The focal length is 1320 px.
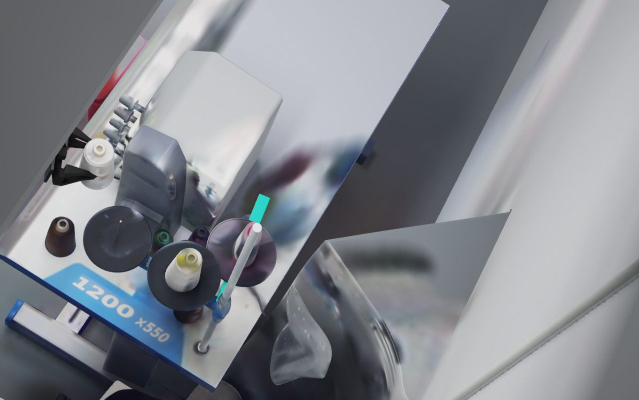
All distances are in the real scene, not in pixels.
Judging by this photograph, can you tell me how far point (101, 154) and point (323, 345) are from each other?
0.58 metres

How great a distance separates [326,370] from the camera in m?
2.66

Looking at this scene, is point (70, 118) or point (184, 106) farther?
point (184, 106)

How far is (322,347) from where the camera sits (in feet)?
8.73

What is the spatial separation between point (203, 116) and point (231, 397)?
0.81 meters

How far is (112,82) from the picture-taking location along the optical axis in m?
3.54

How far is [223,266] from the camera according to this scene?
266.3 centimetres

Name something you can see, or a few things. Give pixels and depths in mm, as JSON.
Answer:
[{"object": "large white thread cone", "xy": [99, 164], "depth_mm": 2553}, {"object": "thread stand", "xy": [120, 236], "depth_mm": 2620}, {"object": "clear plastic cover", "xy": [305, 348], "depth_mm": 2682}]

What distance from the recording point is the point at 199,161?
2.74 m

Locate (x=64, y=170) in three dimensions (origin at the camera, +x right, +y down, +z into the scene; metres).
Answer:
(-0.495, -0.057, 2.562)

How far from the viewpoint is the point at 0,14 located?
1495mm

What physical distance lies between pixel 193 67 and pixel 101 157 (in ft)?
1.27

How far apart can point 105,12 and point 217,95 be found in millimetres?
1284

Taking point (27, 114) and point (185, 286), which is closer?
point (27, 114)

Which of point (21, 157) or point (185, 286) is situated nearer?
point (21, 157)

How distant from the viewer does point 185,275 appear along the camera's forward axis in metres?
2.53

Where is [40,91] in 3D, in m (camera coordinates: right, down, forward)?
(-0.310, -0.120, 1.471)

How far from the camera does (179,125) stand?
2.76 metres
